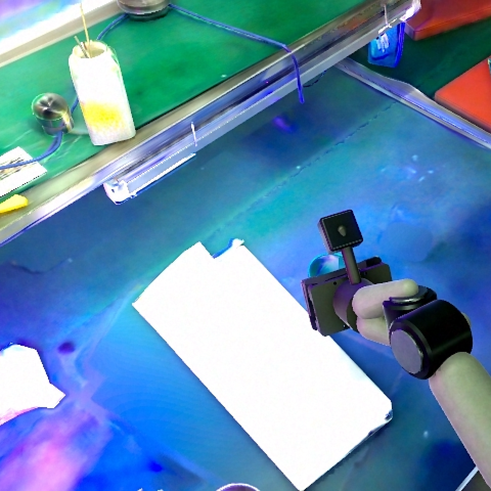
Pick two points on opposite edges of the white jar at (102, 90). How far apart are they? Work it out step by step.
True span ≈ 5.3 cm
Opposite edges: (77, 97), (124, 85)
Apparent span = √((124 - 77)² + (97 - 85)²) = 49 px
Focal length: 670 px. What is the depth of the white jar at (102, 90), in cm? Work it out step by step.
Distance from the camera = focal length × true span / apparent span = 670 × 5.3 / 49 = 72.5 cm
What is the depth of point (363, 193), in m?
1.137
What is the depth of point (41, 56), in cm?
91.8
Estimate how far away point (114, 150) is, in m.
0.795
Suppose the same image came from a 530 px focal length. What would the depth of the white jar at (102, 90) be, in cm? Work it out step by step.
Distance from the camera = focal length × true span / apparent span = 530 × 5.3 / 49 = 57.3 cm
